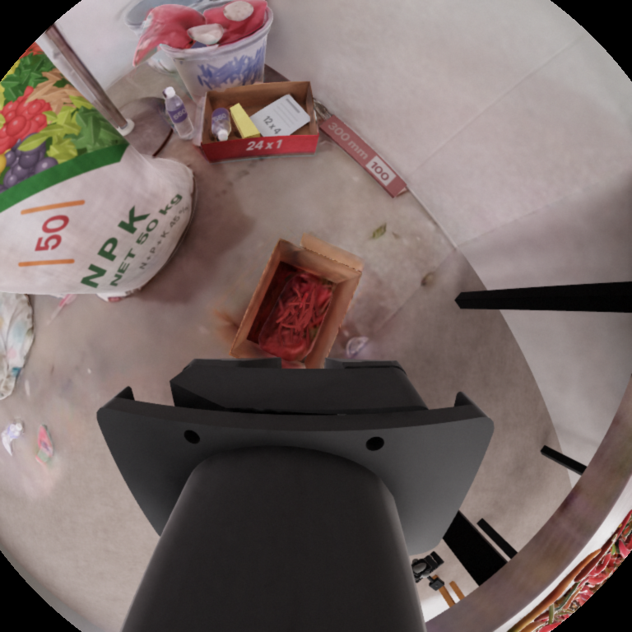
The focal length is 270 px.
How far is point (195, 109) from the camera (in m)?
0.675
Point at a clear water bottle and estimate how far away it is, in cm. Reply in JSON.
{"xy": [179, 118], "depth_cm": 56.5}
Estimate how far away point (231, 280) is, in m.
0.716
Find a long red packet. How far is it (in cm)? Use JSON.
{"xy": [346, 138], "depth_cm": 72.8}
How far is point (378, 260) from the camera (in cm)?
76.6
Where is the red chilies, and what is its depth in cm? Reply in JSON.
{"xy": [287, 332], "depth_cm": 65.8}
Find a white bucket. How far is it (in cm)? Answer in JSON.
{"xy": [219, 71], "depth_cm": 49.6}
